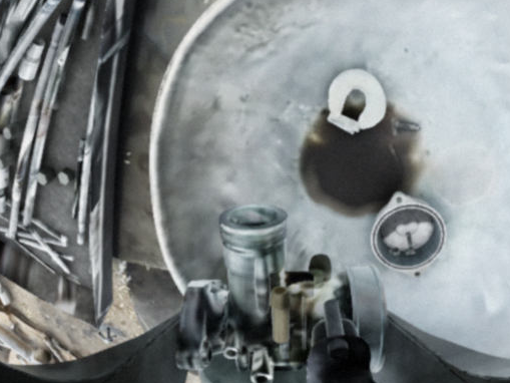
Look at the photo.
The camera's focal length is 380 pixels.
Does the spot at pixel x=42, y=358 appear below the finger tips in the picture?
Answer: yes
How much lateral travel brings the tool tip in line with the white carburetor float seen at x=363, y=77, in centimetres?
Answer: right 5.2 centimetres
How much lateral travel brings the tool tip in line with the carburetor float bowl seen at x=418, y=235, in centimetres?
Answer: right 10.6 centimetres
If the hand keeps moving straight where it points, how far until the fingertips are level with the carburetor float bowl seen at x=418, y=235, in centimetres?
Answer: 11.6 centimetres
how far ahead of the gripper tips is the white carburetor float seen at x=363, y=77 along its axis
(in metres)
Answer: 0.145 metres
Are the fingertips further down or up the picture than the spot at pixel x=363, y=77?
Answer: down
